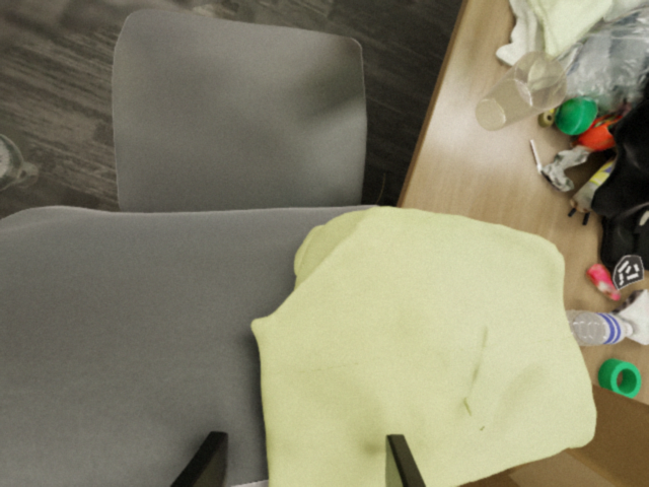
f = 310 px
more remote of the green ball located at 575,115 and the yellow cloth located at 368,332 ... The green ball.
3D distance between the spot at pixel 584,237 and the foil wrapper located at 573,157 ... 14.9 cm.
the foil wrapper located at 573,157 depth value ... 55.4 cm.
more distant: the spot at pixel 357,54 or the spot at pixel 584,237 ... The spot at pixel 357,54.
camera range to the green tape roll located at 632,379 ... 54.6 cm.
